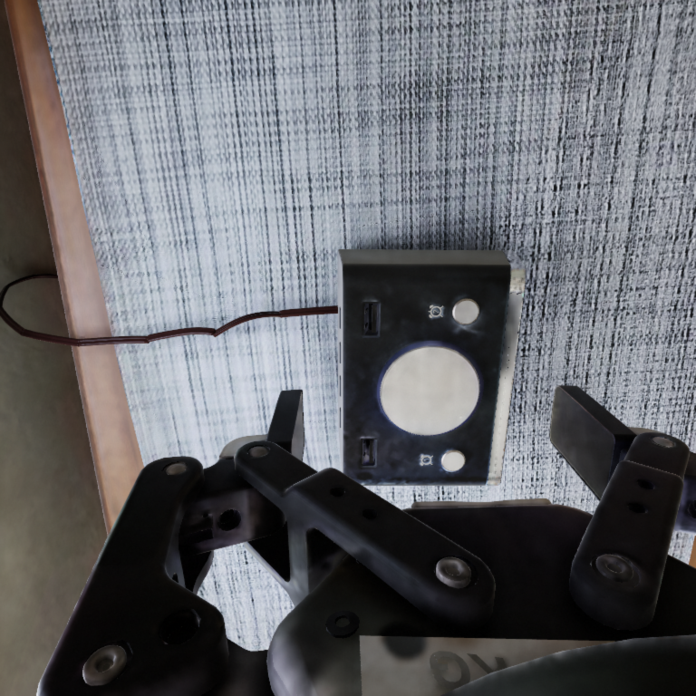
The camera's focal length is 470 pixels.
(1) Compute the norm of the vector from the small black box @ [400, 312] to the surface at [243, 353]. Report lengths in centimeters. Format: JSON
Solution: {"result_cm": 10.8}
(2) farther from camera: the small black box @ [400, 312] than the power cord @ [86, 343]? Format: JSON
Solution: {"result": false}
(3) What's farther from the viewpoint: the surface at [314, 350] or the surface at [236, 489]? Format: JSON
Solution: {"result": "surface at [314, 350]"}
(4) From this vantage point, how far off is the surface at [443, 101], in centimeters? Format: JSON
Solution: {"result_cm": 21.6}
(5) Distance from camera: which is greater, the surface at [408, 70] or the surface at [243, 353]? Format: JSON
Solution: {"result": "surface at [243, 353]"}
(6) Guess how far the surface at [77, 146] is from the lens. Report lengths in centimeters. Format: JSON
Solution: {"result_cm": 22.0}
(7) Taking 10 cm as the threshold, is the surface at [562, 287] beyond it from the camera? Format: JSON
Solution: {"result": true}
